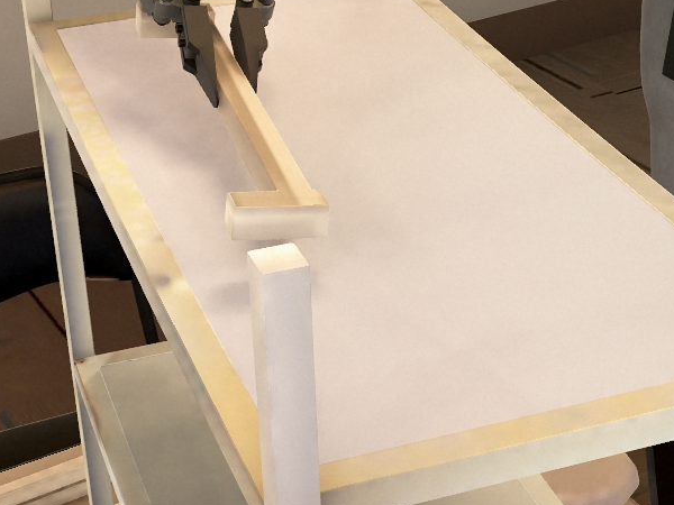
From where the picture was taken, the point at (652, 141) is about 134.0 cm away.
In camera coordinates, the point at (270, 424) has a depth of 48.2 cm.
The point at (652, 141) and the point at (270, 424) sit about 92.4 cm from each other.
